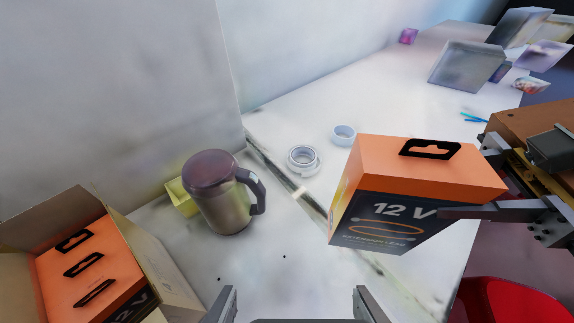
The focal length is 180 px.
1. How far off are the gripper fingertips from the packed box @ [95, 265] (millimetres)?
371 millimetres
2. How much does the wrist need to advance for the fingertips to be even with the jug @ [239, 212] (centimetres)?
35.0 centimetres
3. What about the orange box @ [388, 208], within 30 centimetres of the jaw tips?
yes
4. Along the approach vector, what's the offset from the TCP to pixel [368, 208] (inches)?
3.7 inches
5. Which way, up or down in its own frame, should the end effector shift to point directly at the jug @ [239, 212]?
down
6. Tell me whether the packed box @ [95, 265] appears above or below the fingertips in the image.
above
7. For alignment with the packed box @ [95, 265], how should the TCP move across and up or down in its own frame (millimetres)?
left: 305 millimetres; down: 92 millimetres
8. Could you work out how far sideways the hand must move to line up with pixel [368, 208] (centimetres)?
right: 8.1 centimetres
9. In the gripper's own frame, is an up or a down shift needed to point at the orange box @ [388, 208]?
up
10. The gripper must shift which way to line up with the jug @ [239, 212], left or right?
left
